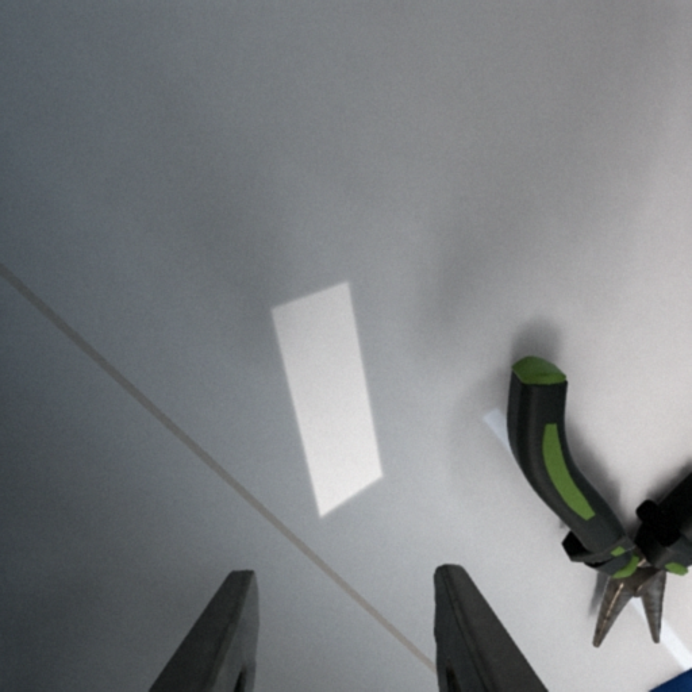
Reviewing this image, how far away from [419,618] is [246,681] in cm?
10.4

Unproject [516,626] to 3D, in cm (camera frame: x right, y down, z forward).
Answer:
(6.2, 10.1, 17.2)

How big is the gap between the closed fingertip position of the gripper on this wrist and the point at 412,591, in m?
0.082

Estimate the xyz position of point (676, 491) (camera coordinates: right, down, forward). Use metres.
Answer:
(0.101, 0.044, 0.145)

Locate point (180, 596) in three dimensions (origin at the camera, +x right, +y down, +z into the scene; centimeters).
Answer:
(-5.8, 8.8, 16.6)

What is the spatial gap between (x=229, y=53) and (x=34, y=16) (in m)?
0.042

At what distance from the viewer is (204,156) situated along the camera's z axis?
0.374ft

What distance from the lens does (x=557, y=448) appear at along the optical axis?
125mm

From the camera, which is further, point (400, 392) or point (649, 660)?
point (649, 660)

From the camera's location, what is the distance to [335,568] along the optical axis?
0.530 ft

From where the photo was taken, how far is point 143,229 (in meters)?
0.120

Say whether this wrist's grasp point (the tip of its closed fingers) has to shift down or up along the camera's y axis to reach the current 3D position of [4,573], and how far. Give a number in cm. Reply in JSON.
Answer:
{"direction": "down", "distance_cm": 2.9}

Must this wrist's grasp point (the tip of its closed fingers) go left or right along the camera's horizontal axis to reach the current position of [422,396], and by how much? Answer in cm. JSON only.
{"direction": "right", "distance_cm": 2.2}

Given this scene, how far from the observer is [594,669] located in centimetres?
18.0

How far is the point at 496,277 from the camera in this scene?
0.410 feet

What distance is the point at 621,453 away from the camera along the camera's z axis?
145mm

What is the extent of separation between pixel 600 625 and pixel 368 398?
0.111 metres

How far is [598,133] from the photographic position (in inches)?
4.43

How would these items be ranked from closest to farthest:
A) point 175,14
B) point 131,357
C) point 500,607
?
point 175,14
point 131,357
point 500,607

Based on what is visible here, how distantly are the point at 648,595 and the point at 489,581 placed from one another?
1.89 inches

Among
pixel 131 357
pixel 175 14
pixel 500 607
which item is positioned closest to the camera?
pixel 175 14

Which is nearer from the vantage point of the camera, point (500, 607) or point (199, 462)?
point (199, 462)

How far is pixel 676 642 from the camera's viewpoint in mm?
175

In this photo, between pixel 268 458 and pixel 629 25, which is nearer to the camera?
pixel 629 25

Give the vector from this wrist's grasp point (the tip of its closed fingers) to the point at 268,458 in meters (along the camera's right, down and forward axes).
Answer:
(-0.024, -0.014, 0.050)

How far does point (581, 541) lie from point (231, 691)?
0.359ft

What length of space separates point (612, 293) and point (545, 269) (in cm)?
2.0
